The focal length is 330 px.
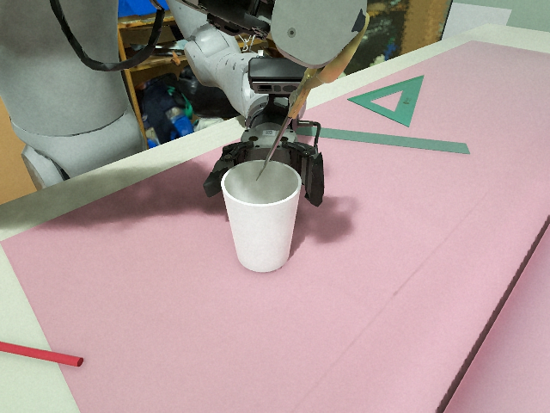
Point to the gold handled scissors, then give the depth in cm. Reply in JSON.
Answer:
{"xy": [326, 74], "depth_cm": 19.9}

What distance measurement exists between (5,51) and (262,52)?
41.4 centimetres

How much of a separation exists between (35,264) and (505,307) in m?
0.513

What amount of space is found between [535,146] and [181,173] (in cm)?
65.4

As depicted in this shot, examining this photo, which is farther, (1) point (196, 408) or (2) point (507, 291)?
(2) point (507, 291)

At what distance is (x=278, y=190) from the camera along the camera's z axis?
393 mm

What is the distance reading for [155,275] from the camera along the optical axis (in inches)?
15.35

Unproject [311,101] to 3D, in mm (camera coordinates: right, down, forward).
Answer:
(87, -250, 799)

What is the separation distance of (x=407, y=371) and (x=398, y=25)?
194.4 cm

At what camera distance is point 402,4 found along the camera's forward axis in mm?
1737

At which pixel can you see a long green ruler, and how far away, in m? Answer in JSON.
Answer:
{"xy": [398, 140], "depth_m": 0.640}

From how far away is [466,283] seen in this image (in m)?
0.384

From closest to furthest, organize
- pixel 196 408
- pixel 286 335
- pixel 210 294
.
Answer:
1. pixel 196 408
2. pixel 286 335
3. pixel 210 294

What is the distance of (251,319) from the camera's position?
34.6 centimetres

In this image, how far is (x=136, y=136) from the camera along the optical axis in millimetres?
734

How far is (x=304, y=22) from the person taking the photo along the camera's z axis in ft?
0.542

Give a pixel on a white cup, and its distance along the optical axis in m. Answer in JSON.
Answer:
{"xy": [257, 250], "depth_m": 0.363}

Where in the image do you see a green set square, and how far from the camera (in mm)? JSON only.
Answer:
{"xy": [406, 114], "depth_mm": 735}

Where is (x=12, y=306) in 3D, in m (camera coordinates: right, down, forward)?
(-0.283, 0.108, 0.360)

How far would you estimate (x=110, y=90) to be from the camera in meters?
0.649

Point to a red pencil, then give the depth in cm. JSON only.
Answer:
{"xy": [61, 356], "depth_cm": 30.8}

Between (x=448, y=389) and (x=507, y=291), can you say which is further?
(x=507, y=291)
